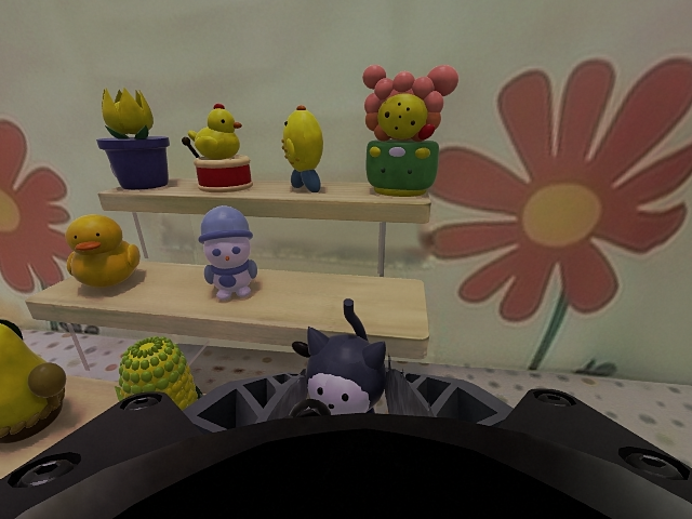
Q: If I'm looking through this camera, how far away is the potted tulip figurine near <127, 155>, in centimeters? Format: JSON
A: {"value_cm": 19.7}
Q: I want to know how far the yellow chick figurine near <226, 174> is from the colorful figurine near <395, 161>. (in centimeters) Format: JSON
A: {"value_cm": 9.8}
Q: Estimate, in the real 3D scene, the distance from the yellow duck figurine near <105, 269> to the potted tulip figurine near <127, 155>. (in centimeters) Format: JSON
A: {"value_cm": 7.6}
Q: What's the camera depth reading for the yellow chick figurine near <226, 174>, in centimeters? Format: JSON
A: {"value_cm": 19.4}
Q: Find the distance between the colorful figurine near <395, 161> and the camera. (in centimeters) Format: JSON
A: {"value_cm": 17.6}
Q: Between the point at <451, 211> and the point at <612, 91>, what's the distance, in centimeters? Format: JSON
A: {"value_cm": 10.4}
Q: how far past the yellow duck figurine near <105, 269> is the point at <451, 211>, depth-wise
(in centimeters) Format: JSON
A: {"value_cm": 6.1}
